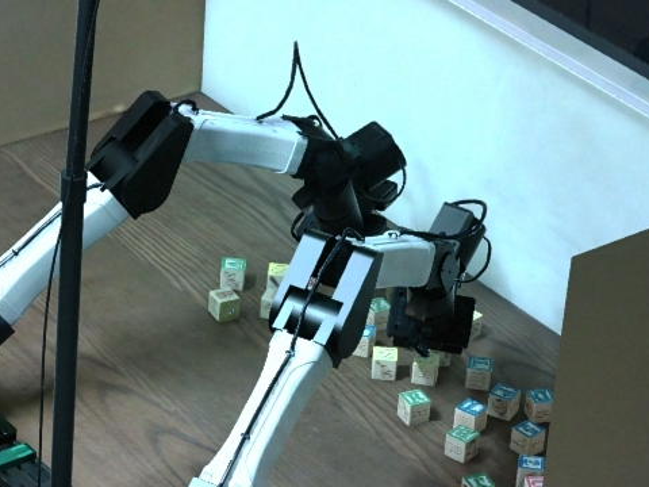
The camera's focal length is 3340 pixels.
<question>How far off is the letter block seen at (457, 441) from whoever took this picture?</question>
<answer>4.02 metres.</answer>
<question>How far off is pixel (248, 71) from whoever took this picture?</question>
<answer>4.71 metres.</answer>
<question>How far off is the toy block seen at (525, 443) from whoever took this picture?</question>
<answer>4.04 metres.</answer>
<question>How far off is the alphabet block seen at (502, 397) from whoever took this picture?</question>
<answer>4.10 metres.</answer>
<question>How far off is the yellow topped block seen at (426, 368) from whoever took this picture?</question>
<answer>4.16 metres.</answer>
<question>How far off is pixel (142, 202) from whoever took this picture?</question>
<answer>3.96 metres.</answer>
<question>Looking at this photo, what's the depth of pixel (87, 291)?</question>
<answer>4.31 metres.</answer>
